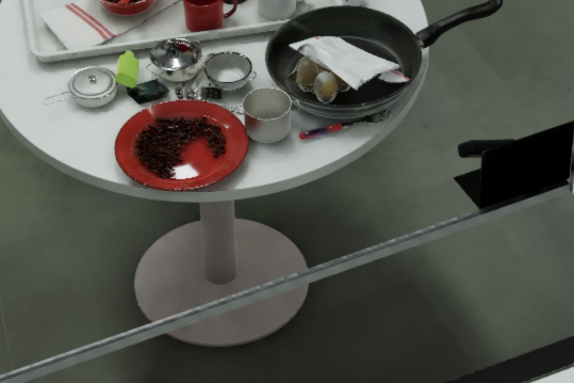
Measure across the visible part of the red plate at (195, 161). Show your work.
True span: about 26.1 cm
Edges: (113, 145), (249, 145)
Apparent span = 249 - 113 = 136 px
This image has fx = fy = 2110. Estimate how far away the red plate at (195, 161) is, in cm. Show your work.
Depth = focal length * true span / apparent span = 2110 * 26.1 / 136 = 404.9 cm
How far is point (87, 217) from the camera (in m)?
5.008
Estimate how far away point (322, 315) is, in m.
4.755
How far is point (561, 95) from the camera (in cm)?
524.6
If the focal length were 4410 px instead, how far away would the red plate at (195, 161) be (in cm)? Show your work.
Depth = focal length * true span / apparent span = 4410 * 26.1 / 136 = 846.3 cm
